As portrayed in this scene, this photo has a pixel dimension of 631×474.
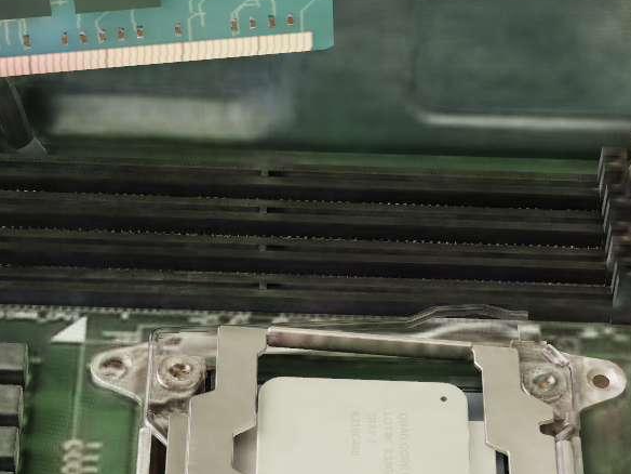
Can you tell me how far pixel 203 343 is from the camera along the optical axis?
1.505 feet

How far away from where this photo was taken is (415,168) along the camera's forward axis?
489mm

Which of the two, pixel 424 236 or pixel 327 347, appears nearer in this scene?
pixel 327 347

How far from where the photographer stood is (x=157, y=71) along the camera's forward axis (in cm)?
48.9

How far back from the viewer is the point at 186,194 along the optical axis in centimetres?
48.7

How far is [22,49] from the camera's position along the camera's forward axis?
0.263 metres

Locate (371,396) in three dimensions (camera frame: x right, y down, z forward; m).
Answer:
(0.010, 0.030, 0.443)

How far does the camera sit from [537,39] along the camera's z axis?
478mm

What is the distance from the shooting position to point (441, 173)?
489 mm

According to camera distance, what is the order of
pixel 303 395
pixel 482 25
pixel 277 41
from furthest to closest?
1. pixel 482 25
2. pixel 303 395
3. pixel 277 41

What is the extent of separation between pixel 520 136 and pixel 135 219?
0.273 feet

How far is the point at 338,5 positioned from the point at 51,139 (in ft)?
0.232

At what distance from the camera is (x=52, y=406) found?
1.473ft

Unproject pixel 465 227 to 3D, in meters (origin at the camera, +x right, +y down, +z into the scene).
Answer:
(0.030, -0.002, 0.479)

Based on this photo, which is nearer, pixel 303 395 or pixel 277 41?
pixel 277 41

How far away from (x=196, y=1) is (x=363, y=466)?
185 millimetres

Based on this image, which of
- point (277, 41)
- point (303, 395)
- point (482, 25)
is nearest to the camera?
point (277, 41)

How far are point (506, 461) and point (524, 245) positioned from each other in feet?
0.192

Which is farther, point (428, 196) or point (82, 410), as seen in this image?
point (428, 196)

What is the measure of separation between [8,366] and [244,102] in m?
0.083

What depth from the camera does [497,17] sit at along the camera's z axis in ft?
1.554

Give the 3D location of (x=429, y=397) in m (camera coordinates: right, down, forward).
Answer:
(0.021, 0.030, 0.443)

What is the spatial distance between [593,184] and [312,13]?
0.766ft
